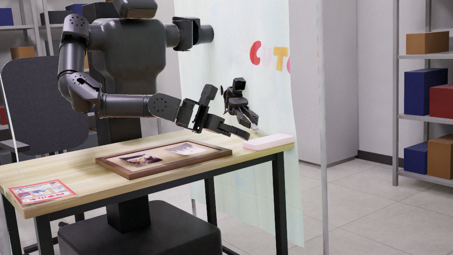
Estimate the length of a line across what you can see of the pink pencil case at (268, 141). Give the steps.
True span ≈ 20.7 cm
Edge pixels: (242, 147), (294, 136)
Apparent span = √((294 - 242)² + (147 - 136)²) = 53 px
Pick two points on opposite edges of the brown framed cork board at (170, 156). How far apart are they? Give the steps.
True span ≈ 40.5 cm
Edge pixels: (109, 170), (220, 146)
Apparent span = √((220 - 109)² + (170 - 146)²) = 114 px
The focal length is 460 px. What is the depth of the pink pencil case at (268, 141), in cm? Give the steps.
Distance from the camera = focal length · true span / apparent span = 460 · 20.7 / 53 = 179.7 cm
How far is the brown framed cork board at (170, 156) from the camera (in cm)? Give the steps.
Distance from the camera = focal length · true span / apparent span = 460 · 40.5 / 114 = 163.4 cm
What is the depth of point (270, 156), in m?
1.76
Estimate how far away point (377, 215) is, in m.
2.89
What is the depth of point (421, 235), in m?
2.57
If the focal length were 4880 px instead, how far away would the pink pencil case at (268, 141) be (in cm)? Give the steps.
Distance from the camera = focal length · true span / apparent span = 4880 · 20.7 / 53 = 1906.0 cm
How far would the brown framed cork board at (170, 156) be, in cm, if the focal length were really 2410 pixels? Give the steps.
Distance from the camera = focal length · true span / apparent span = 2410 · 40.5 / 114 = 856.2 cm
